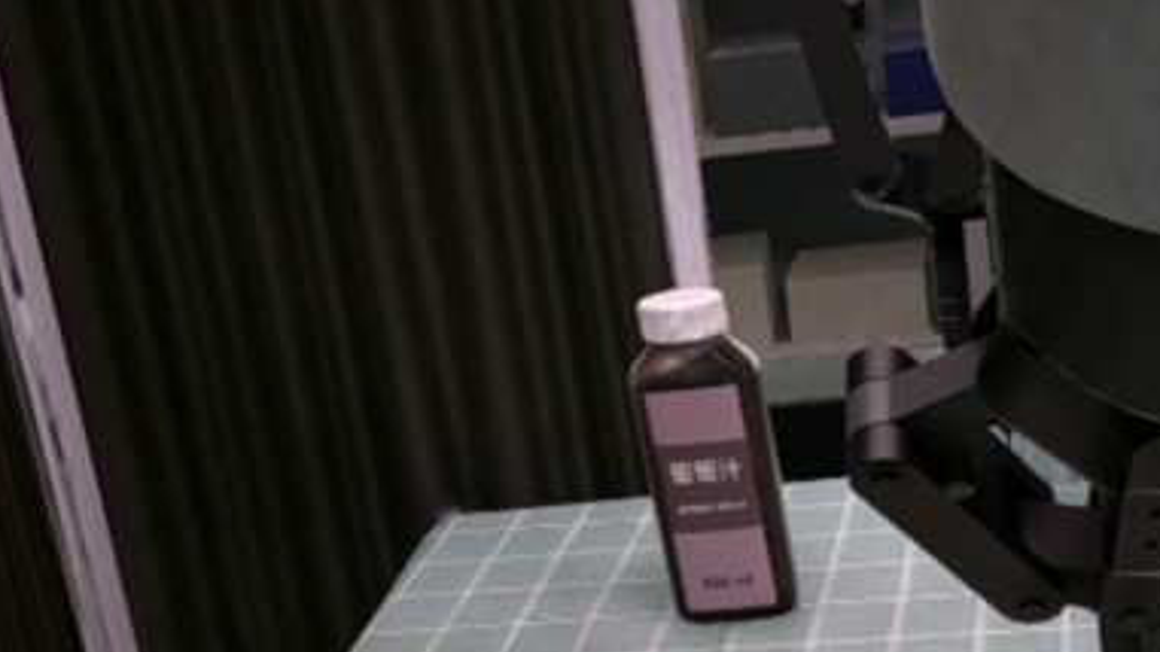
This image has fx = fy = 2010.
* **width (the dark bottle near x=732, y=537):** 61 mm.
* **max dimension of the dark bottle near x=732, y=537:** 139 mm.
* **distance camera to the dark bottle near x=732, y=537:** 946 mm.
